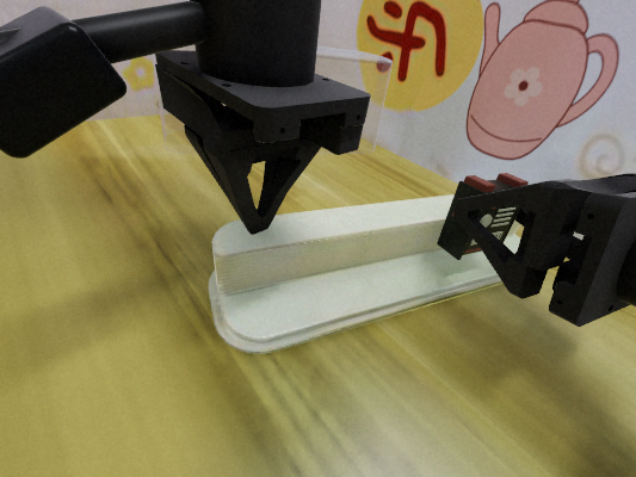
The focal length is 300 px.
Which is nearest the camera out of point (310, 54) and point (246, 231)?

Point (310, 54).

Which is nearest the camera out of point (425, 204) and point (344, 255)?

Point (344, 255).

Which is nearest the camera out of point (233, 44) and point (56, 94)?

Point (56, 94).

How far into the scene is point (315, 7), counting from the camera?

12.6 centimeters.

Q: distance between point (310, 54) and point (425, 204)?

18.3 centimeters.

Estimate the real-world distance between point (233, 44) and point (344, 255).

15.6 centimeters.

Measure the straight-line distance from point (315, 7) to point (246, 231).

13.5 centimeters.

